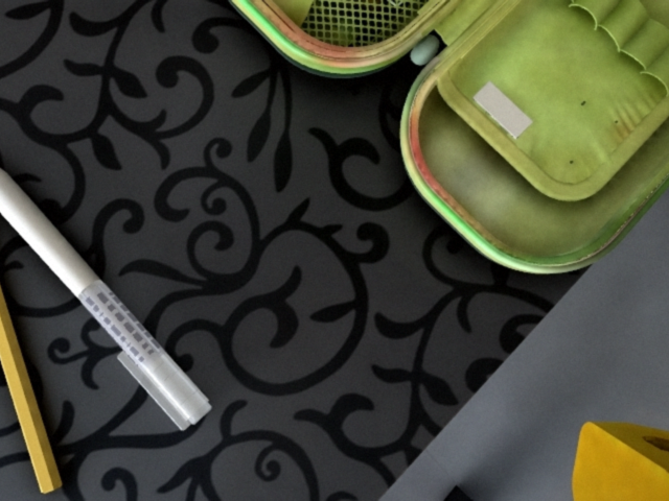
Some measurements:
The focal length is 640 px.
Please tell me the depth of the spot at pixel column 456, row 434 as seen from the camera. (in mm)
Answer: About 681 mm.
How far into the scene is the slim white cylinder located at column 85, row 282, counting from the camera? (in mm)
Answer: About 245 mm.
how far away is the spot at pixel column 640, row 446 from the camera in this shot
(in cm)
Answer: About 8.0 cm.
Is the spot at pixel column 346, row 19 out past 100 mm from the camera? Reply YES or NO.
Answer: YES.
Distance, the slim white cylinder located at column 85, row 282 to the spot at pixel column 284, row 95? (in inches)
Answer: About 4.4 in.
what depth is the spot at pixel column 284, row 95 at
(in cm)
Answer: About 27.1 cm.
